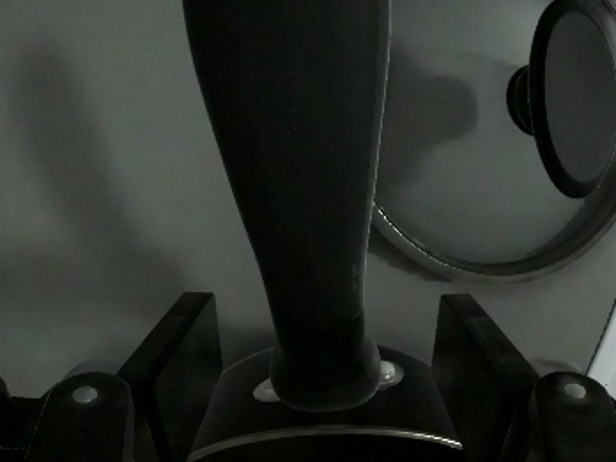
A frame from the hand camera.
- camera range to point (310, 300): 75 mm
- point (423, 416) vs point (535, 326) nearer: point (423, 416)
- closer: point (140, 301) or point (261, 438): point (261, 438)
- Euclidean point (310, 300)–point (190, 232): 107 mm
